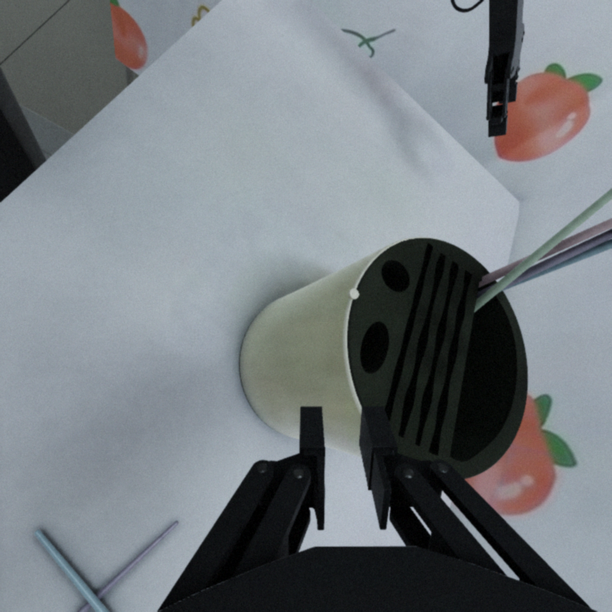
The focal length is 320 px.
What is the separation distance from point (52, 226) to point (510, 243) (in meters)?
0.661

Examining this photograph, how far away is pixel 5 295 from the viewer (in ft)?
0.876

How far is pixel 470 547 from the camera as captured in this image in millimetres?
71

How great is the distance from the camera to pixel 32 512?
0.807 ft

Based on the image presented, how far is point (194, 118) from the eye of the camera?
1.220 feet

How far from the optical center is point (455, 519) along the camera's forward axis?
0.253ft

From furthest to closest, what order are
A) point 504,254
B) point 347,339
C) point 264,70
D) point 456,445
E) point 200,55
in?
point 504,254, point 264,70, point 200,55, point 456,445, point 347,339

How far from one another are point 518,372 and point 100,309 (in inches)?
13.39

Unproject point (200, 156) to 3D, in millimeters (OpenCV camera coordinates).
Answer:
(-120, -169, 365)

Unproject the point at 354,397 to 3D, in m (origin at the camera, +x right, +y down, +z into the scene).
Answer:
(0.024, 0.046, 0.163)

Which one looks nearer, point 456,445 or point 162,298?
point 456,445

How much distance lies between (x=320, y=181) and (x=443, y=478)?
40.2cm

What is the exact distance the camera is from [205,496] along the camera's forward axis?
0.296 metres

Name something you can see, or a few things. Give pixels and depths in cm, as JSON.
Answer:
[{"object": "purple chopstick", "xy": [137, 560], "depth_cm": 26.2}, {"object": "pale green chopstick", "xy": [537, 256], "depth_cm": 17.7}, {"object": "light blue chopstick", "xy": [90, 599], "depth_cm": 24.2}]

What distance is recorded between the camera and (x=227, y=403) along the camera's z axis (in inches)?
12.64

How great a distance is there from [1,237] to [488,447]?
402mm

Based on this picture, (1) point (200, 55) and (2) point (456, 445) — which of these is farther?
(1) point (200, 55)

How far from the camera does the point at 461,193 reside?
54.9 cm
